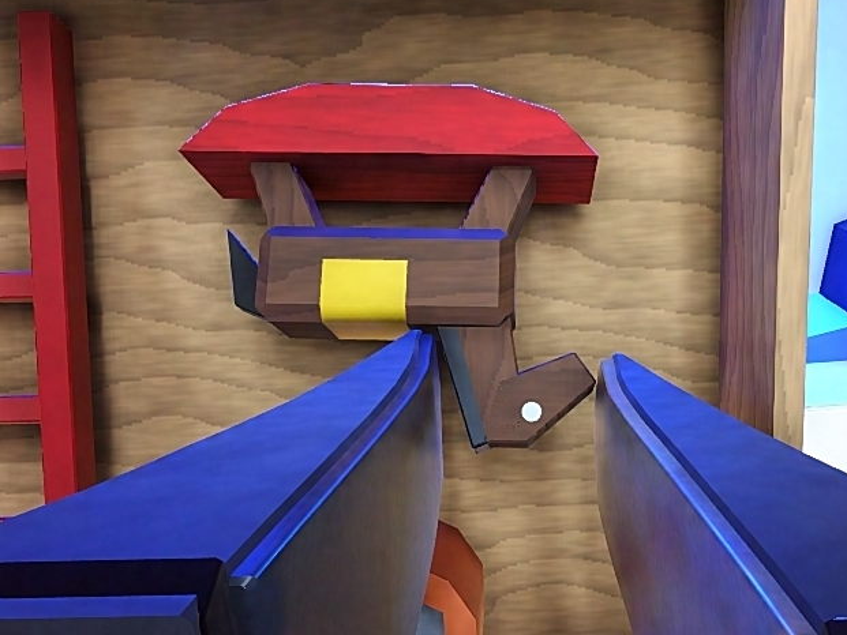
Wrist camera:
- Check whether the ladder sits less than 4cm away from the jaw tips. (Y/N)
- N
